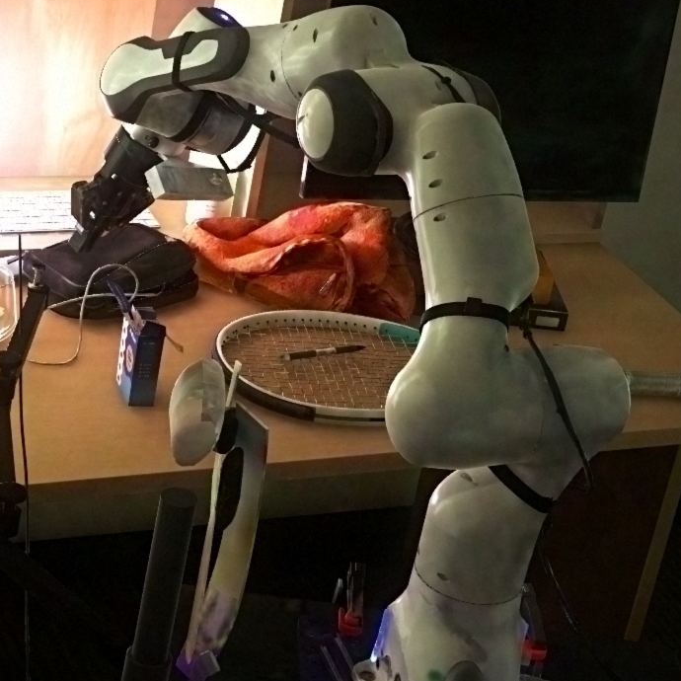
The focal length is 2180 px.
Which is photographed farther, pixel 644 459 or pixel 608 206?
pixel 608 206

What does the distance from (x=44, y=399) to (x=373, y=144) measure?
74.9 cm

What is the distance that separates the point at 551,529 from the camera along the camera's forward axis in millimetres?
3497

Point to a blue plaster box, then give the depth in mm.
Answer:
[133, 386], 2704 mm

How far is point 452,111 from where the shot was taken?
82.31 inches

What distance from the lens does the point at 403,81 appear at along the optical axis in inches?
84.95

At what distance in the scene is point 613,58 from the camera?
3073 mm

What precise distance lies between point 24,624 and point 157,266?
2.836ft

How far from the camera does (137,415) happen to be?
2702 millimetres

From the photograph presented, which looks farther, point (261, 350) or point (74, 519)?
point (74, 519)

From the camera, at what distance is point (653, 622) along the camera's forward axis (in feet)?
12.841

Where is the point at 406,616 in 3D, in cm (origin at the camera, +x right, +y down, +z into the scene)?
(6.5, 27.4, 216.1)

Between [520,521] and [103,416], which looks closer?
[520,521]

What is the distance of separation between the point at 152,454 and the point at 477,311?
711 mm

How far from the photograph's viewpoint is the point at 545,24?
3.011 meters

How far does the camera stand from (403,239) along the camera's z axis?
309.8 centimetres

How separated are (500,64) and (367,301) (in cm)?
37.8

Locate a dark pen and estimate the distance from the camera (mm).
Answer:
[359, 347], 2927 mm

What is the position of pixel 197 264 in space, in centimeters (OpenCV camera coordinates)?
(-20.0, -10.7, 304.8)
